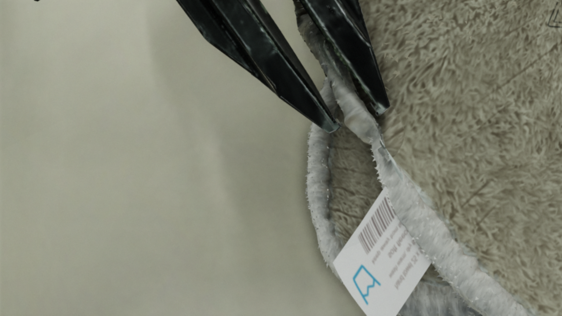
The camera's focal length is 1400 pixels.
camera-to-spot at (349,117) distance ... 37 cm
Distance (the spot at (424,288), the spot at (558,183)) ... 5 cm
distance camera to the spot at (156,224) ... 42 cm
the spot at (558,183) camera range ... 37 cm
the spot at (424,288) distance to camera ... 40 cm
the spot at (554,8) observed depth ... 38 cm
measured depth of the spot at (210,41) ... 36 cm
